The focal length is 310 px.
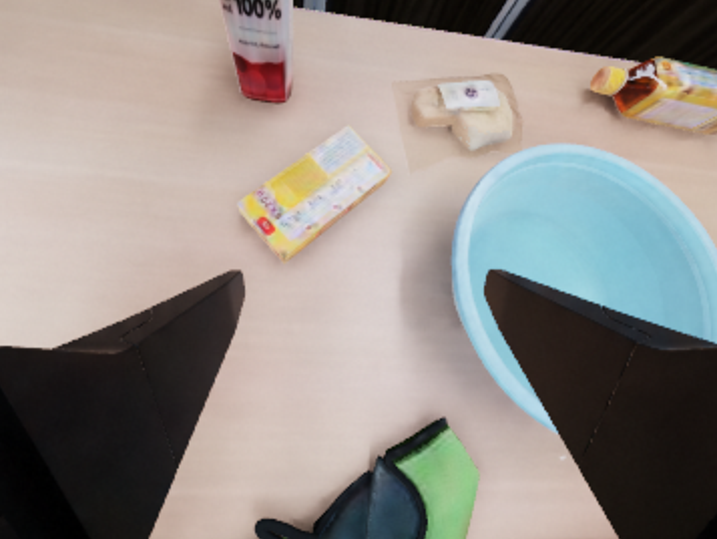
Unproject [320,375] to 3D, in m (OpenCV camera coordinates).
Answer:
(-0.041, 0.098, 0.306)

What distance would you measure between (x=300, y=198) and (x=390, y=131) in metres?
0.15

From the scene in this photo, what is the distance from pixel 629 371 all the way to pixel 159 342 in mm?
96

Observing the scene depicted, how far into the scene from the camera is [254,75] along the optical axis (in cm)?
30.3

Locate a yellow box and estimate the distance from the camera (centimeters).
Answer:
(334, 171), 31.6 centimeters

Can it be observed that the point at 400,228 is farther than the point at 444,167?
No

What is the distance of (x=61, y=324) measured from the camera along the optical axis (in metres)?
0.27

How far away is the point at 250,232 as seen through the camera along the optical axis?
316mm

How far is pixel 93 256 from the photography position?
28.1 centimetres

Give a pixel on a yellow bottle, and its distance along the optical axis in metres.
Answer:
(695, 99), 0.408 metres

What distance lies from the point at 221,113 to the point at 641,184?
440 millimetres

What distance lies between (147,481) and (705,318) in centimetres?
42.6

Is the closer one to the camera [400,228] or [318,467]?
[318,467]

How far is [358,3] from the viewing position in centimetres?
74.1

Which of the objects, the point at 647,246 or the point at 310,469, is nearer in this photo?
the point at 310,469

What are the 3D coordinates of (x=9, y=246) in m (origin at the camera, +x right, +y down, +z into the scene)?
(-0.332, -0.024, 0.267)

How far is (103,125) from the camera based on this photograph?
0.997 ft

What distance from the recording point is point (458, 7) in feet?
2.71

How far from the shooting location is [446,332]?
0.34 metres
